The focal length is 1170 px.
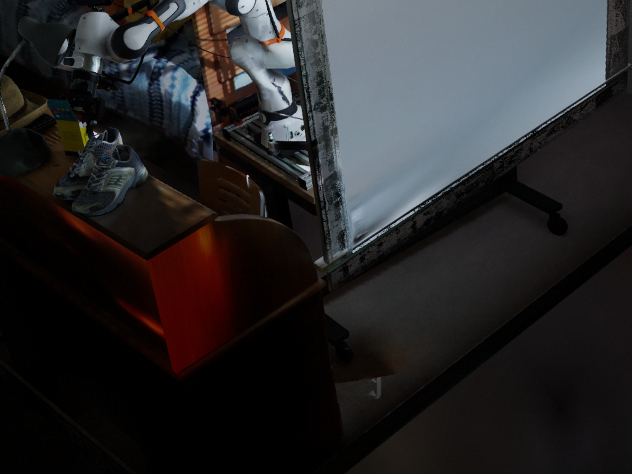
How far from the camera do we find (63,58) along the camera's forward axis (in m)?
3.259

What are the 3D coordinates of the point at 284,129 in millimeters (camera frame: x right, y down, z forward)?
(-106, -360, 3914)

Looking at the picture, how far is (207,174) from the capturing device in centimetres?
399.8

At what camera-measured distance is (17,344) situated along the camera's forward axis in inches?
164.43

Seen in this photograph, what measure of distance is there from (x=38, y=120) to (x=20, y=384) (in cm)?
115.5

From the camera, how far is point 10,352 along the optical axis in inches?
168.89

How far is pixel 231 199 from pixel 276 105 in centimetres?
34.9

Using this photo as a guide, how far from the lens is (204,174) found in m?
4.007

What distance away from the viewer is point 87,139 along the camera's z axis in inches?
129.81

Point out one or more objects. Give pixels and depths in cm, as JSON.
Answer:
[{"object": "dark grey desk lamp", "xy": [47, 37], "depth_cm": 312.6}]

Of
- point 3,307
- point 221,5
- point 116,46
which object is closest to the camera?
point 116,46

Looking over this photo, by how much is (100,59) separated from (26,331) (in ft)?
3.804

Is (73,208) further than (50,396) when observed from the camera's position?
No

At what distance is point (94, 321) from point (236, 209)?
691mm

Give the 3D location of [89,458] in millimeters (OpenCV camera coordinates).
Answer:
(-765, 749, 3951)

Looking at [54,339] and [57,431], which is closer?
[54,339]

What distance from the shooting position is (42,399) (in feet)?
13.236

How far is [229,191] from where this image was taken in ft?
12.911
